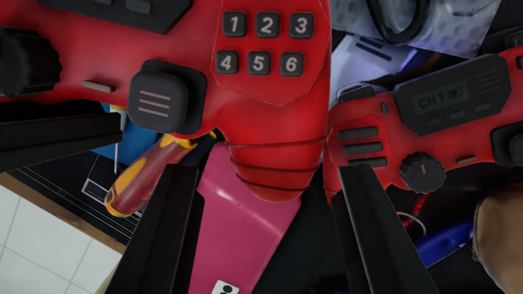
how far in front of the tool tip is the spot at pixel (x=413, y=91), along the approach 53 millimetres.
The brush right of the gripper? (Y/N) Y.
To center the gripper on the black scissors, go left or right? Right.
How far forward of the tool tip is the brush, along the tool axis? 41 millimetres.
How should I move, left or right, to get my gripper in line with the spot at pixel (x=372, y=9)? Right.
